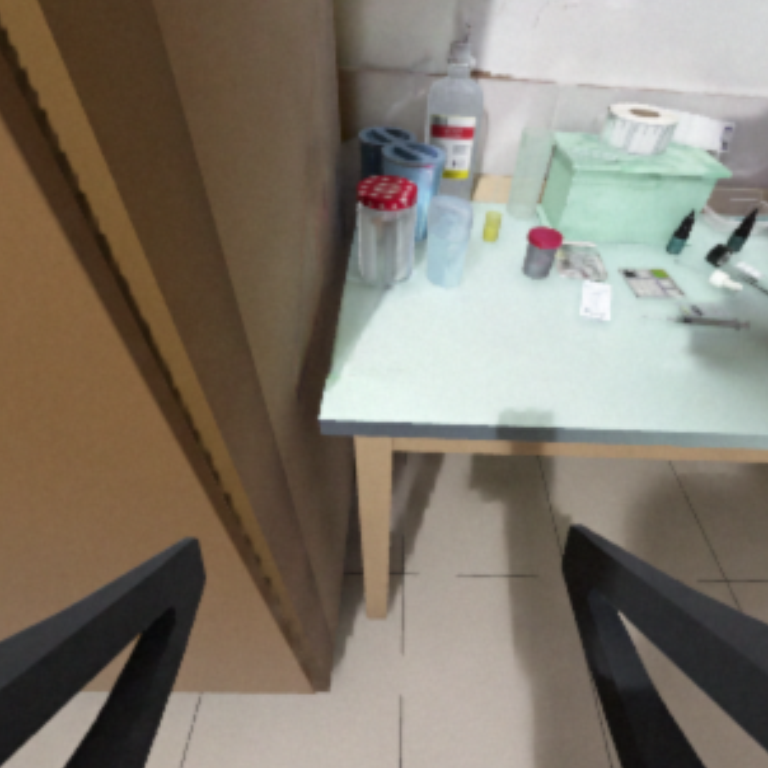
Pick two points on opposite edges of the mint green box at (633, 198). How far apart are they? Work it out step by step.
Physical size ≈ 13.2 cm
Edges: (628, 244), (638, 155)
Size in the image = √((638 - 628)² + (244 - 155)²) = 90 px
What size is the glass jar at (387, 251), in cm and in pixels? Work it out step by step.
Physical size ≈ 9.7 cm
Edges: (387, 211), (387, 284)
Size in the image = 284 - 211 = 73 px
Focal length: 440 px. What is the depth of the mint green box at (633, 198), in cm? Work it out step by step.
Depth = focal length · physical size / size in the image = 440 · 13.2 / 90 = 64.5 cm
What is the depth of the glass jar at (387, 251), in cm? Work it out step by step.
Depth = focal length · physical size / size in the image = 440 · 9.7 / 73 = 58.5 cm
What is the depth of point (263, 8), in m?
0.336
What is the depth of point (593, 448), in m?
0.545
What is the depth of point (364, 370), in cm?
49.5
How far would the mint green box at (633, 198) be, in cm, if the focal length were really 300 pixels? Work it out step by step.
Depth = focal length · physical size / size in the image = 300 · 13.2 / 90 = 44.0 cm
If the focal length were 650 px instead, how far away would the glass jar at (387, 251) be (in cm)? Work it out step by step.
Depth = focal length · physical size / size in the image = 650 · 9.7 / 73 = 86.4 cm
